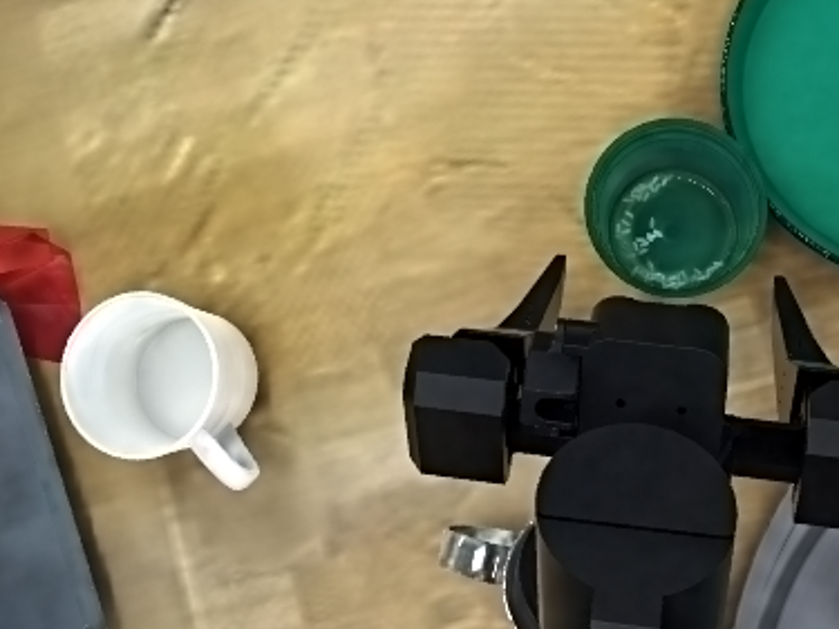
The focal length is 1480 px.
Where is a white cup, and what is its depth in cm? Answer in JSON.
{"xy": [117, 368], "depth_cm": 70.4}
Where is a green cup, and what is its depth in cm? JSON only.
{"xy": [647, 191], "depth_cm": 69.8}
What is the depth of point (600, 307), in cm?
51.1
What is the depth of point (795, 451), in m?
0.544
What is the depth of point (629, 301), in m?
0.510
